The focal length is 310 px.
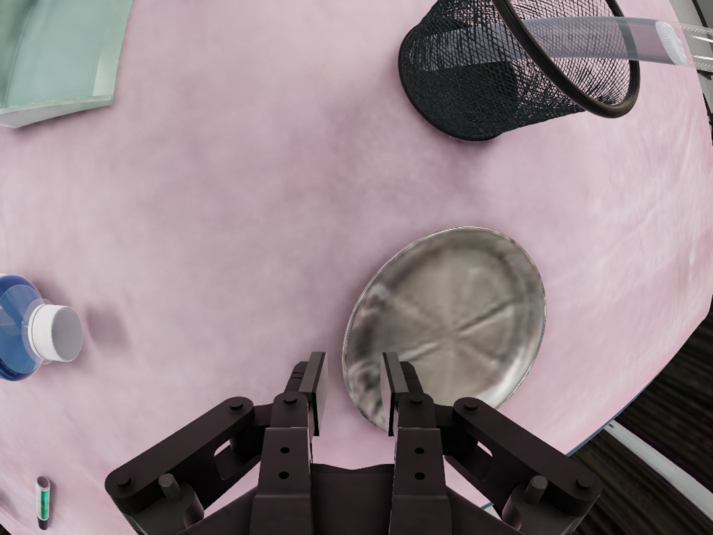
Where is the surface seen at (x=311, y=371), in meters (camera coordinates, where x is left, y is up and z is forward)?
(0.018, -0.042, 0.121)

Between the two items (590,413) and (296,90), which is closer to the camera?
(296,90)

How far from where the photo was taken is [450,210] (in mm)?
170

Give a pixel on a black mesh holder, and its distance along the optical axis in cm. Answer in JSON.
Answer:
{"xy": [439, 93], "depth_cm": 12.9}

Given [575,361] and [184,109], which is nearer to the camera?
[184,109]

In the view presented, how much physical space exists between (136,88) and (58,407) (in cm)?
22.9

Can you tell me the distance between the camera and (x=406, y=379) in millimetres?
122

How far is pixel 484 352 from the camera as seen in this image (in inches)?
7.59

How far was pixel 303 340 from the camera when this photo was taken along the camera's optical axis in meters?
0.167

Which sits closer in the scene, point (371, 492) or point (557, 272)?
point (371, 492)

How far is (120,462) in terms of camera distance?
0.157 meters

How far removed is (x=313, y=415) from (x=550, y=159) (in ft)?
0.696

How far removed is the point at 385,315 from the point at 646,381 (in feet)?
1.308

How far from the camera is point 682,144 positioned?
223 mm

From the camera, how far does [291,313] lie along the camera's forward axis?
0.534 feet

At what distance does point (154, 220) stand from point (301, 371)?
108 millimetres

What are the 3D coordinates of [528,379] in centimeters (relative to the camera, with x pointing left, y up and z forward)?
(-13.6, -8.9, 21.1)

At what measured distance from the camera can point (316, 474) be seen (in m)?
0.068
